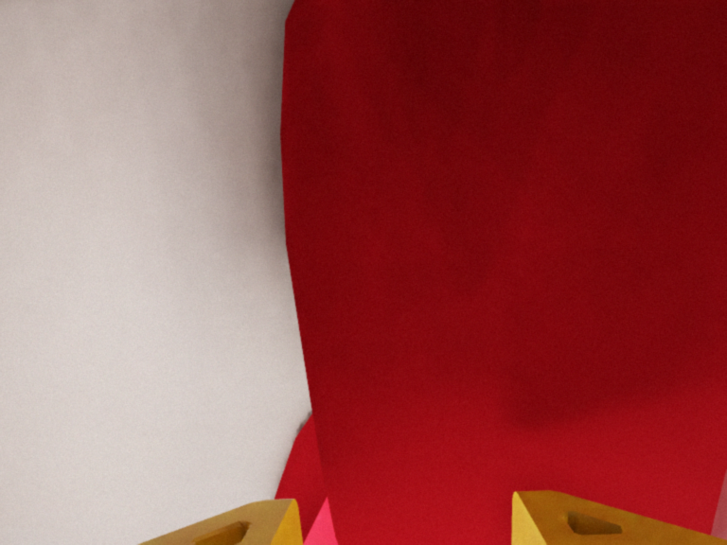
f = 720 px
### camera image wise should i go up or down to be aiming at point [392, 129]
up

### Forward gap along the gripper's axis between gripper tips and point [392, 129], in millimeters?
15 mm

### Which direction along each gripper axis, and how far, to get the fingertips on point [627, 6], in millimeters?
right 25 mm; up 62 mm; forward 19 mm

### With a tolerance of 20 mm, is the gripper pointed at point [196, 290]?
no

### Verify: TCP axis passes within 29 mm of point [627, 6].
no

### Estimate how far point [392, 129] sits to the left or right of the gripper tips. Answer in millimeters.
left 2 mm

